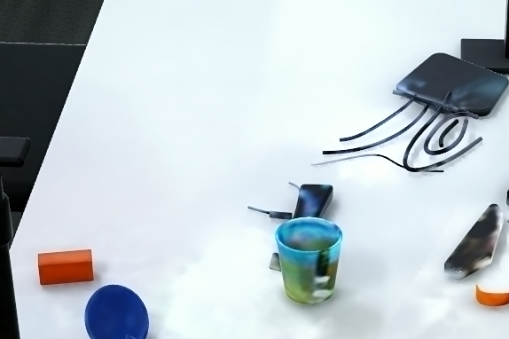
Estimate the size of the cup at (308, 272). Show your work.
Physical size ≈ 9.7 cm
Edge pixels: (308, 217), (308, 304)
Apparent size = 304 − 217 = 87 px
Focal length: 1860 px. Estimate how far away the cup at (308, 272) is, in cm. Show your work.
Distance from the camera = focal length × physical size / apparent size = 1860 × 9.7 / 87 = 207.4 cm
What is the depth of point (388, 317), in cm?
204.6
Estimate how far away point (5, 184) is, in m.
2.727
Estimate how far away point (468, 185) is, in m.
2.275
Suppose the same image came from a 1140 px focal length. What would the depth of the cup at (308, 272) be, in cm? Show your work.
Distance from the camera = focal length × physical size / apparent size = 1140 × 9.7 / 87 = 127.1 cm
